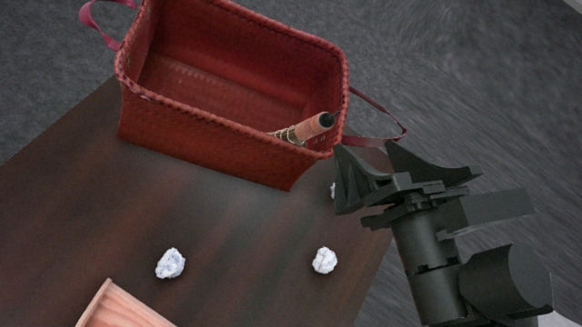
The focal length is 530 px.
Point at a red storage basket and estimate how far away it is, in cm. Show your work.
Pixel: (199, 52)
Edges: (211, 169), (261, 14)
Span in pixels = √((261 − 211)² + (169 − 14)²) = 163 px
Physical span ≈ 28.8 cm
Depth = focal length × physical span / span in pixels = 530 × 28.8 / 163 = 93.6 cm
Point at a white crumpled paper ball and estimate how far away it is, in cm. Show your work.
Pixel: (170, 270)
Edges: (161, 277), (179, 253)
Span in pixels = √((179 − 161)² + (277 − 253)²) = 30 px
Physical span ≈ 4.4 cm
Depth = focal length × physical span / span in pixels = 530 × 4.4 / 30 = 77.7 cm
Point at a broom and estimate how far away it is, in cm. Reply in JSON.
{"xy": [301, 131], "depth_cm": 75.3}
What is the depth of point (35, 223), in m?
0.782
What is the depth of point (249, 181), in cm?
96.3
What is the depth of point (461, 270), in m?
0.474
